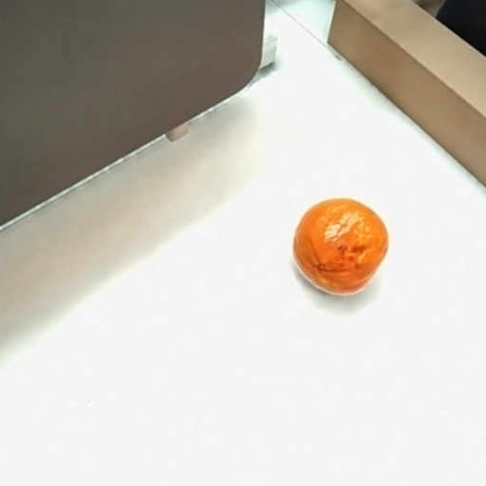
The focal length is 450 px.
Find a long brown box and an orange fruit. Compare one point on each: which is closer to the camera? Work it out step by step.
Long brown box: at (427, 56), depth ≈ 42.3 cm
Orange fruit: at (335, 245), depth ≈ 33.1 cm
Comparison: 33.1 < 42.3
Closer: orange fruit
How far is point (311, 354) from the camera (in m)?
0.363
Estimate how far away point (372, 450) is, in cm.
33.0
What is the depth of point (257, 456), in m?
0.331
